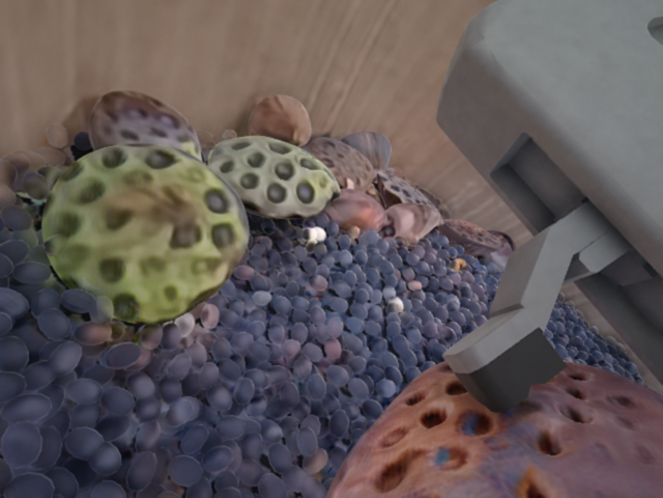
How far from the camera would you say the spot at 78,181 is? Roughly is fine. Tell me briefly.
Looks like 19cm.

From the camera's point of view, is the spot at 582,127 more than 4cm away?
Yes

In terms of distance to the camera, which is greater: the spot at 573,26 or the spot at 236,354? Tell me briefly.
That's the spot at 236,354.

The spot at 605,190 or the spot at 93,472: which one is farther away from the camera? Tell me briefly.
The more distant is the spot at 93,472.

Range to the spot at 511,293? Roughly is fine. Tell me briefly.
Around 9cm.

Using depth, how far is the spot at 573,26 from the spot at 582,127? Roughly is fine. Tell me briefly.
That's roughly 3cm.

